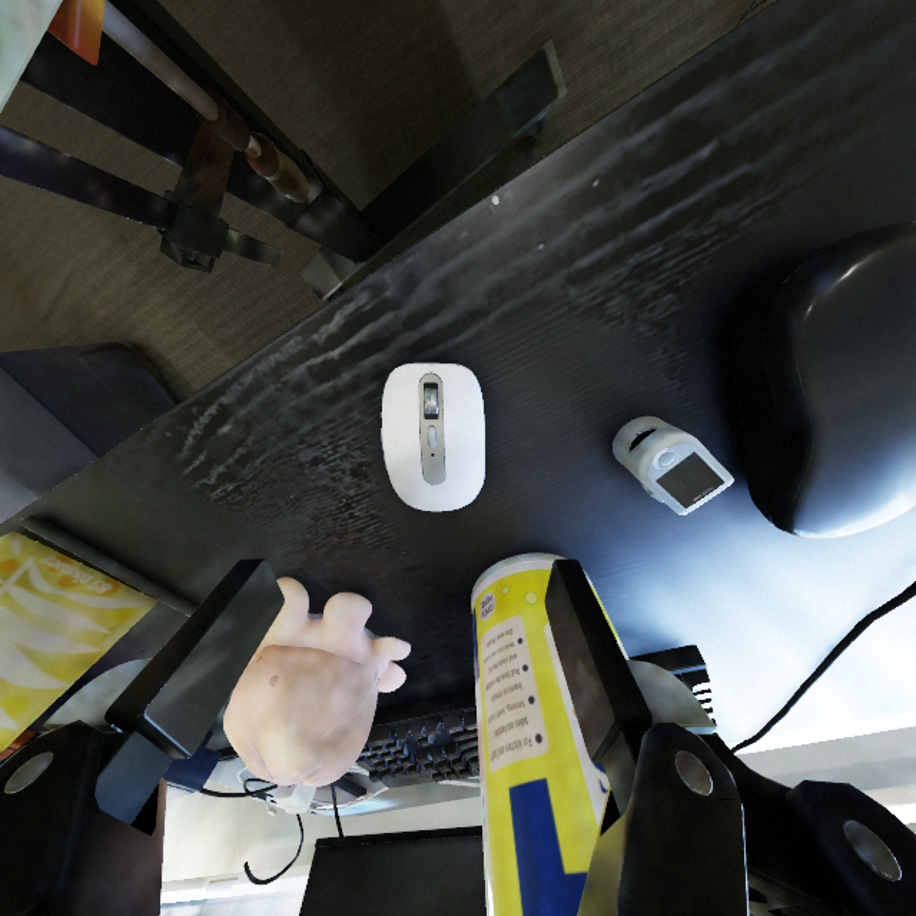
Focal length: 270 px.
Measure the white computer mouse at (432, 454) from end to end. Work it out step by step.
Real span ≈ 8.9 cm
Opposite edges: (432, 363), (432, 510)
Apparent span = 510 - 363 = 147 px
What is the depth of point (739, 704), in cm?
35.7
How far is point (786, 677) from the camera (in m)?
0.33
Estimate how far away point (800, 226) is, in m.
0.13
